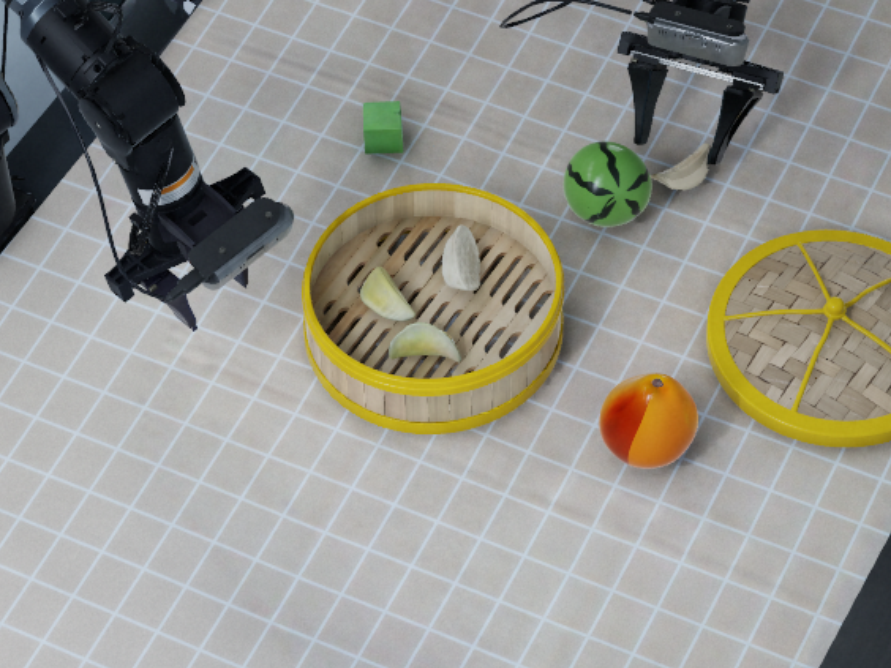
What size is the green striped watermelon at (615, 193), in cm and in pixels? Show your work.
Physical size ≈ 7.6 cm
Edge pixels: (575, 153), (638, 216)
Size in pixels = √((638 − 575)² + (216 − 153)²) = 89 px
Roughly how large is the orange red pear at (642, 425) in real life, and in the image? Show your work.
Physical size ≈ 8.0 cm
Edge pixels: (614, 454), (682, 386)
Size in pixels = √((682 − 614)² + (454 − 386)²) = 96 px
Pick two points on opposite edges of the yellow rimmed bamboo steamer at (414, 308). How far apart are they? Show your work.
Physical size ≈ 21.4 cm
Edge pixels: (303, 308), (562, 308)
Size in pixels = 562 − 303 = 259 px
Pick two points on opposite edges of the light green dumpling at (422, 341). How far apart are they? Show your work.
Physical size ≈ 5.2 cm
Edge pixels: (392, 340), (454, 343)
Size in pixels = √((454 − 392)² + (343 − 340)²) = 62 px
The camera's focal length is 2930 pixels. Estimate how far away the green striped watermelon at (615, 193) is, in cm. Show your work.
Depth = focal length × physical size / size in pixels = 2930 × 7.6 / 89 = 250.2 cm
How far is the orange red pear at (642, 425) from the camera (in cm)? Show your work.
Depth = focal length × physical size / size in pixels = 2930 × 8.0 / 96 = 244.2 cm
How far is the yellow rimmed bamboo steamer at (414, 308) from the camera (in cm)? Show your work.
Depth = focal length × physical size / size in pixels = 2930 × 21.4 / 259 = 242.1 cm
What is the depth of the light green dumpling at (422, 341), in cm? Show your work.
Depth = focal length × physical size / size in pixels = 2930 × 5.2 / 62 = 245.7 cm
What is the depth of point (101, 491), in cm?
241.1
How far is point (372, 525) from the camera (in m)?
2.38
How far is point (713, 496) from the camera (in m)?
2.38
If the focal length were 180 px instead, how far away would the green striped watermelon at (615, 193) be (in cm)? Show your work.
Depth = focal length × physical size / size in pixels = 180 × 7.6 / 89 = 15.4 cm
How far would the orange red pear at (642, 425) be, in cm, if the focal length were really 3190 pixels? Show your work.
Depth = focal length × physical size / size in pixels = 3190 × 8.0 / 96 = 265.8 cm
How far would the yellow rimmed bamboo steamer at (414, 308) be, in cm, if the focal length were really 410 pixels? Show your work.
Depth = focal length × physical size / size in pixels = 410 × 21.4 / 259 = 33.9 cm
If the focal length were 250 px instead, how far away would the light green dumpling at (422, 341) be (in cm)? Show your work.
Depth = focal length × physical size / size in pixels = 250 × 5.2 / 62 = 21.0 cm
